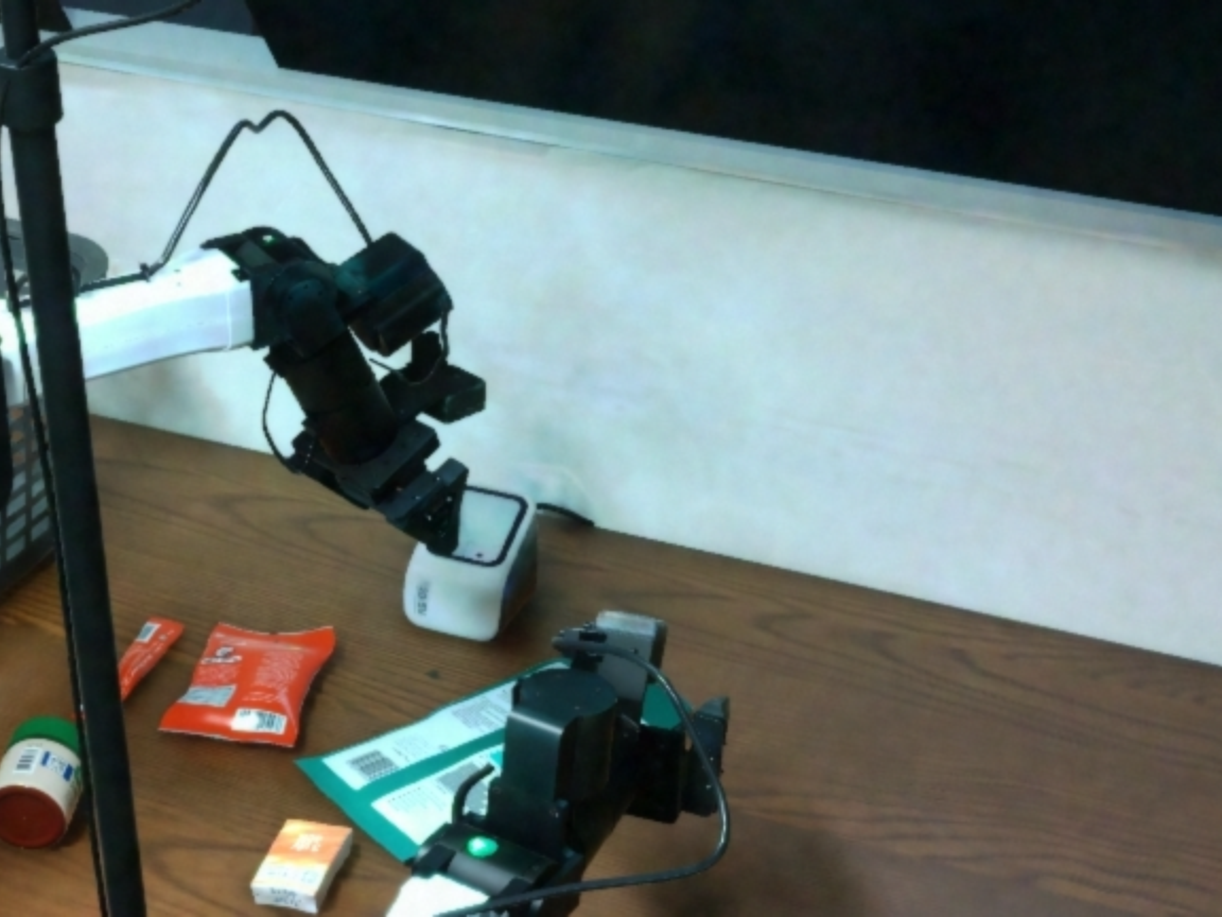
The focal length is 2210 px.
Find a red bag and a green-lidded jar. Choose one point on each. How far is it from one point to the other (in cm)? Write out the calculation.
Red bag: at (240, 699), depth ≈ 179.5 cm
Green-lidded jar: at (39, 788), depth ≈ 163.5 cm
Gap across the image ≈ 13.9 cm
Depth gap = 179.5 - 163.5 = 16.0 cm
Total distance = sqrt(gap across the image^2 + depth gap^2) = sqrt(13.9^2 + 16.0^2) = 21.2 cm
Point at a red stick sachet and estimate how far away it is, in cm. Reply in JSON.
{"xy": [149, 637], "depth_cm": 189.6}
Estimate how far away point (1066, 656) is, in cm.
191.8
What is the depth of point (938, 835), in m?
1.707
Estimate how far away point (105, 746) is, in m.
1.316
